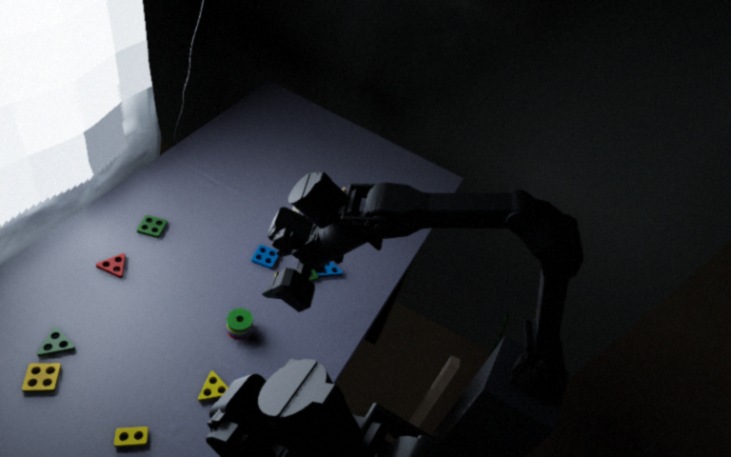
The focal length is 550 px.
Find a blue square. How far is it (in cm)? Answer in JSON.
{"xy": [260, 254], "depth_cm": 109.6}
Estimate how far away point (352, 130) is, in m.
1.453
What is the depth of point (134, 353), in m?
0.910
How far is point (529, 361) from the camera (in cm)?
94.7
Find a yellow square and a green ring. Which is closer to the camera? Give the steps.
Yellow square: at (29, 378), depth ~ 83.8 cm
Green ring: at (243, 320), depth ~ 97.0 cm
Compare the depths: 83.8 < 97.0
Closer: yellow square
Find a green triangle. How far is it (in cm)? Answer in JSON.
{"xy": [54, 348], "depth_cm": 87.7}
